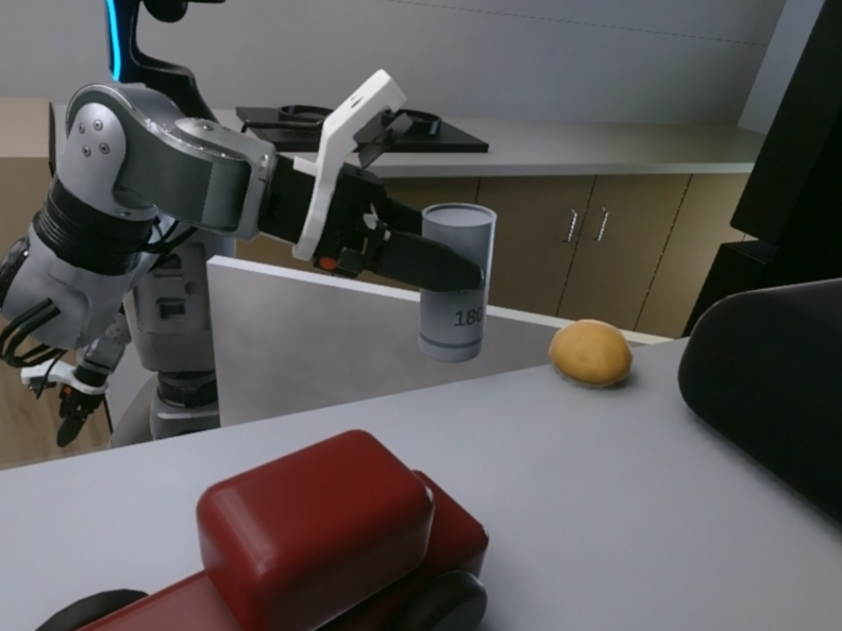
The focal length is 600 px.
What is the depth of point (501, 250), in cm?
207.4
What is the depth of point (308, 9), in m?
1.94
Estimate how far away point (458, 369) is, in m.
0.56
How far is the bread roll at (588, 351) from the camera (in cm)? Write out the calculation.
Physical size ≈ 5.6 cm
Endpoints: (551, 342), (632, 363)
Size in the image = √((632 − 551)² + (363 − 342)²) = 84 px
Distance = focal length × physical size ÷ size in the image = 600 × 5.6 ÷ 84 = 40.0 cm
